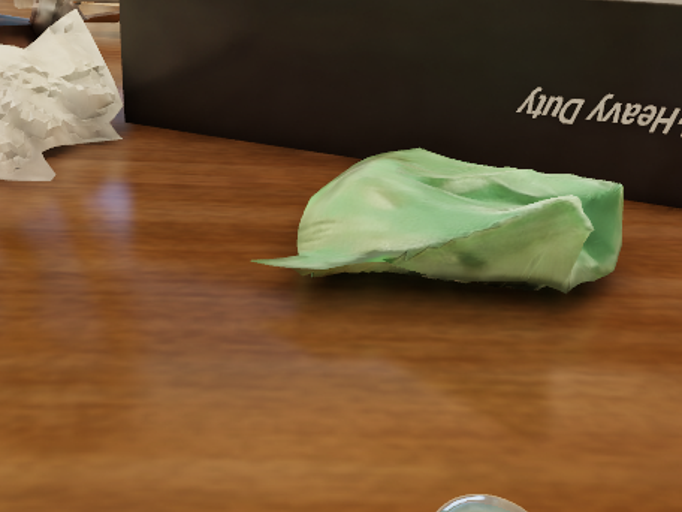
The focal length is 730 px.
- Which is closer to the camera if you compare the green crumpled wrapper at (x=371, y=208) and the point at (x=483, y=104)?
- the green crumpled wrapper at (x=371, y=208)
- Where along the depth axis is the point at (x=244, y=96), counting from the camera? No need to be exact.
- approx. 28 centimetres
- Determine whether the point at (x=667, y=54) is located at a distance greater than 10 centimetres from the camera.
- yes
